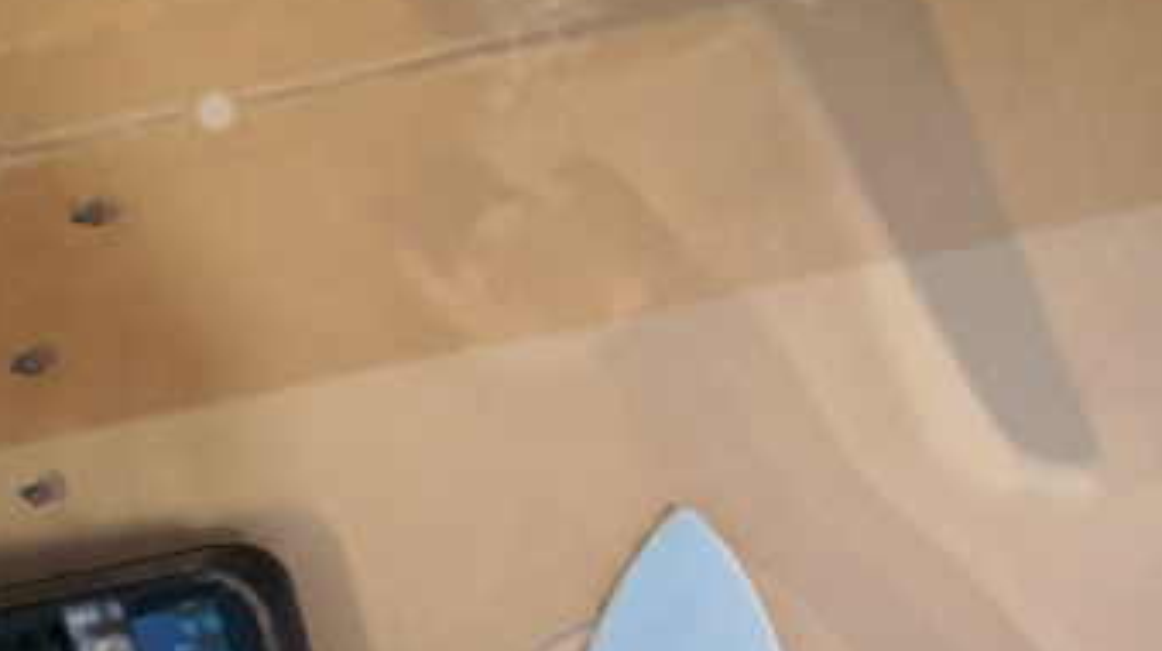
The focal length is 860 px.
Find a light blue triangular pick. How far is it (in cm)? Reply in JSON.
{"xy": [731, 645], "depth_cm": 15.4}
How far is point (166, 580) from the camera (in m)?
0.139
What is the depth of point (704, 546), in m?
0.152
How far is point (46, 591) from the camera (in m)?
0.143
